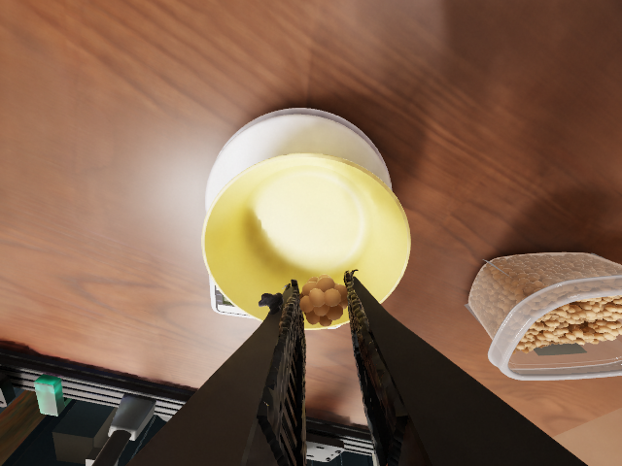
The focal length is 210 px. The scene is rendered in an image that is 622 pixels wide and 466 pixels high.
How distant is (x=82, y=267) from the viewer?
0.23 metres

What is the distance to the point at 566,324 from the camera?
212 millimetres

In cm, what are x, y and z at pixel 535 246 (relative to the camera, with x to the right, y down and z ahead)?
(23.9, 1.4, 22.1)

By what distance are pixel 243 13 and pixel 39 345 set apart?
0.47m

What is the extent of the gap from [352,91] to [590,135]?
201 mm

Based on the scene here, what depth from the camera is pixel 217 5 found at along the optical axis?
0.435ft

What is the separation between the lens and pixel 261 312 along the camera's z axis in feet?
0.48

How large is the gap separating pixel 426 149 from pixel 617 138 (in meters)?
0.16

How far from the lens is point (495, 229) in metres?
0.21

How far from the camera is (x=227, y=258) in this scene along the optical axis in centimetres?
13.8

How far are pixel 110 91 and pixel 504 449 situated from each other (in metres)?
0.25

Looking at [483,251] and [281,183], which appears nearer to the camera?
[281,183]

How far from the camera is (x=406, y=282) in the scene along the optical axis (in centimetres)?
24.1

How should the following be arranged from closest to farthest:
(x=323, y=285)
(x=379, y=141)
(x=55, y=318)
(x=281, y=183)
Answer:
(x=323, y=285) → (x=281, y=183) → (x=379, y=141) → (x=55, y=318)

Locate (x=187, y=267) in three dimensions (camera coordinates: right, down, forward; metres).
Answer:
(-0.135, 0.038, 0.227)

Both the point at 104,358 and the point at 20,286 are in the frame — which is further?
the point at 104,358

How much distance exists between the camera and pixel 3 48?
0.14m

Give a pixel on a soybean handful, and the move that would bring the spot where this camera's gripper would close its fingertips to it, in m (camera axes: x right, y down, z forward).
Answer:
(575, 330), offset (0.262, 0.070, 0.110)
